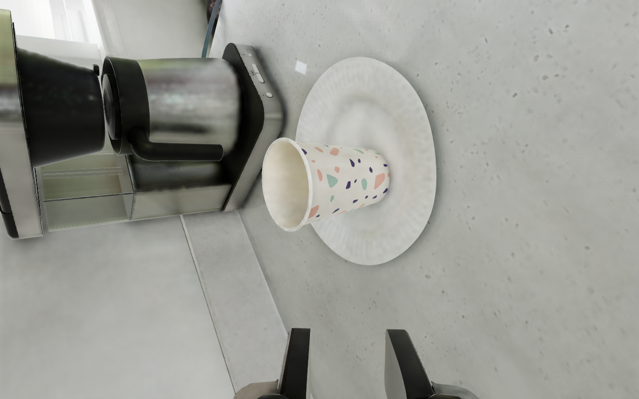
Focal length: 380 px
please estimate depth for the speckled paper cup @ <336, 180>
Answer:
34.1 cm
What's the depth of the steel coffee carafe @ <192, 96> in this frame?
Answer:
51.5 cm
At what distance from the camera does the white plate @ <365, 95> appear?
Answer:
40.1 cm
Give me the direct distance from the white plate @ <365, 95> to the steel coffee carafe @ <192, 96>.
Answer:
25.1 cm
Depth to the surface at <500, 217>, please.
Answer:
30.3 cm
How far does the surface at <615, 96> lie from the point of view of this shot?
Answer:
23.4 cm
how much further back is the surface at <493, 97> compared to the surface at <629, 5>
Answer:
7.3 cm
